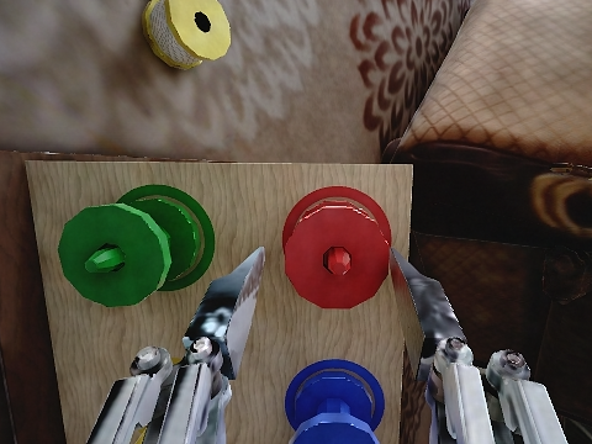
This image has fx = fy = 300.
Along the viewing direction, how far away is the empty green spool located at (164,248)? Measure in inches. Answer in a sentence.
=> The empty green spool located at (164,248) lies at roughly 6 in from the camera.
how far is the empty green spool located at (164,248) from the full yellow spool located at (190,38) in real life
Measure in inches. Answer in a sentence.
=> As the crow flies, the full yellow spool located at (190,38) to the empty green spool located at (164,248) is 6 in.
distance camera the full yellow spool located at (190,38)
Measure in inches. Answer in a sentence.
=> Along the camera's viewing axis, the full yellow spool located at (190,38) is 8 in out.
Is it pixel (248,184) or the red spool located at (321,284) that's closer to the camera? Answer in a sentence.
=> Comparing pixel (248,184) and the red spool located at (321,284), the smaller distance from the camera belongs to the red spool located at (321,284).
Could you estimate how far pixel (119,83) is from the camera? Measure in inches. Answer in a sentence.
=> The distance between the lens and pixel (119,83) is 9 in.
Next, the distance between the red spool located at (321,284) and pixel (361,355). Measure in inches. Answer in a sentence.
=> The vector from the red spool located at (321,284) to pixel (361,355) has a length of 3 in.
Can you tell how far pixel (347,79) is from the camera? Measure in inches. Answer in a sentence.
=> Seen from the camera, pixel (347,79) lies at a depth of 17 in.
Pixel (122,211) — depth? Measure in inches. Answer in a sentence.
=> From the lens, pixel (122,211) is about 5 in away.
